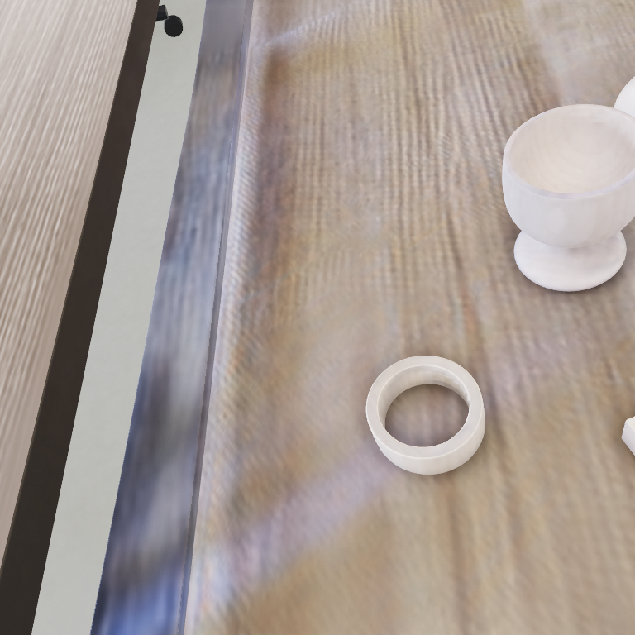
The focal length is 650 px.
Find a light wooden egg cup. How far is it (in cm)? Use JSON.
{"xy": [577, 202], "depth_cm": 21.7}
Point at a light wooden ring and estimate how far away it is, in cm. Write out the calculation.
Location: (428, 460)
Edge pixels: (408, 358), (446, 472)
Span in the image = √((446 − 408)² + (472 − 358)²) = 120 px
Physical span ≈ 4.4 cm
Depth = focal length × physical span ÷ span in the image = 650 × 4.4 ÷ 120 = 23.8 cm
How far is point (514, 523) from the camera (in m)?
0.220
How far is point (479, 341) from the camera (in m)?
0.263
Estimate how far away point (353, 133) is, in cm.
35.8
